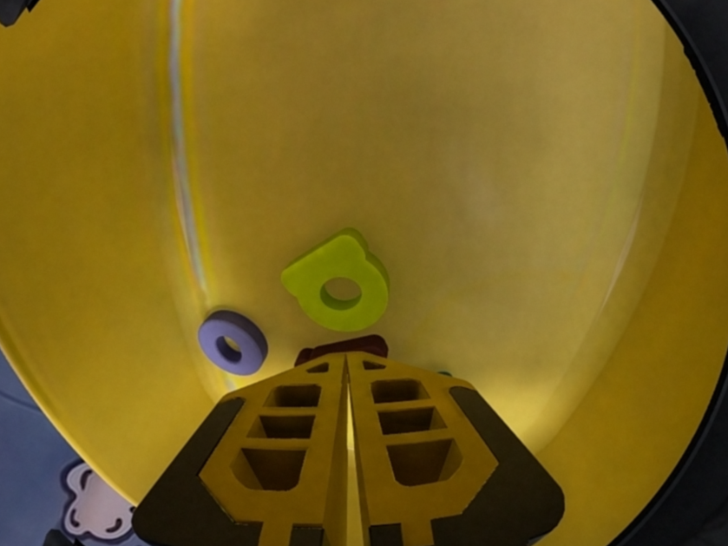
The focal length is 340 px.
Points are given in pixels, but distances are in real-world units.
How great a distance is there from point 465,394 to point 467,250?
34 millimetres

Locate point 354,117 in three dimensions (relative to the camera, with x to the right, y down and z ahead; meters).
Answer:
(-0.002, -0.033, 0.068)

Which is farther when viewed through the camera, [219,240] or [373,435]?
[219,240]

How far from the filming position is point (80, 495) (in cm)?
12.0

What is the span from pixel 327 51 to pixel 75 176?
0.204 ft

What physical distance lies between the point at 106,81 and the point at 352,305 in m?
0.08

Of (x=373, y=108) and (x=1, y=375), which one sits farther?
(x=1, y=375)

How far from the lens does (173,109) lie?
7.1 centimetres

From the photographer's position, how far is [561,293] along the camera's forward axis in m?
0.08

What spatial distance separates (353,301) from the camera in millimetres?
88

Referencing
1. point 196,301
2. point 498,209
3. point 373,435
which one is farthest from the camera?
point 196,301

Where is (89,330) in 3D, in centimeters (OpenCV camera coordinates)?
(-6.8, 1.4, 6.4)

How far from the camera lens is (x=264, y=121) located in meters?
0.07

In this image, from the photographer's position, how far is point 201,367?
113mm

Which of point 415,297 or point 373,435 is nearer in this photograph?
point 373,435

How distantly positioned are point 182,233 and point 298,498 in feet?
0.26

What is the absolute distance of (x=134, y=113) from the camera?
0.06m

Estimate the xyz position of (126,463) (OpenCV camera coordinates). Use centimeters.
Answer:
(-7.5, 6.1, 7.6)

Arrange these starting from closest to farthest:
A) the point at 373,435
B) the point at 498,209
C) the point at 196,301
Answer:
the point at 373,435
the point at 498,209
the point at 196,301

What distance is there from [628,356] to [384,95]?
0.290ft

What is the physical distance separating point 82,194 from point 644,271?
13.7cm

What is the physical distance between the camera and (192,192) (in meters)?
0.08

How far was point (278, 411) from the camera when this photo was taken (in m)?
0.06
